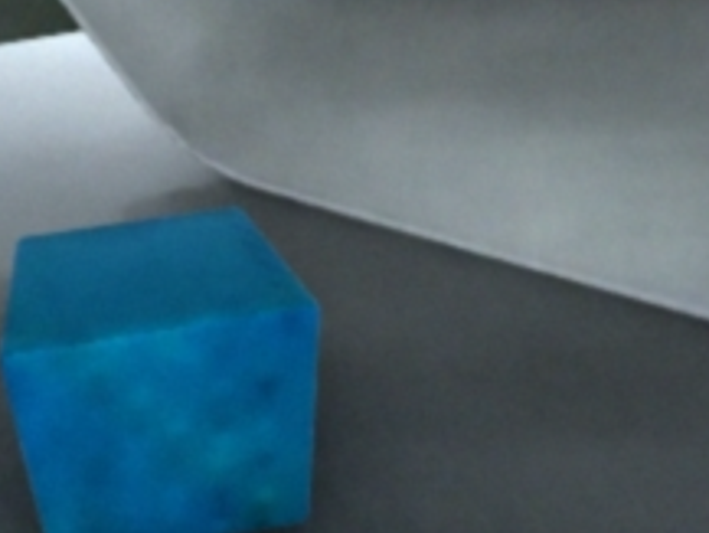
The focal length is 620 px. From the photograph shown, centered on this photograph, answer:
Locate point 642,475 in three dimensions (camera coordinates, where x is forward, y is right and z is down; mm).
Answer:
(118, 40, 34)

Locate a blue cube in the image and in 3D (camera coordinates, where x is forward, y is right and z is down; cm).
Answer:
(129, 367), at (7.1, -2.9, 1.3)

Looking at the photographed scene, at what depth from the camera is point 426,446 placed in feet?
0.38

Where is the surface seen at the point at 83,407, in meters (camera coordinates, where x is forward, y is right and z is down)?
(0.071, -0.035, 0.018)

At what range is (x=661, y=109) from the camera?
0.634 feet

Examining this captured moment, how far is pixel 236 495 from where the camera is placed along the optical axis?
8.8 centimetres

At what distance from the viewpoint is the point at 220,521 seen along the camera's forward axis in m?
0.09

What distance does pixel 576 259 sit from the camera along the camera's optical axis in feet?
0.59

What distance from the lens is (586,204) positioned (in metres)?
0.19

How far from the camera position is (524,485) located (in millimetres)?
112

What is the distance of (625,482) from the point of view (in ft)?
0.38
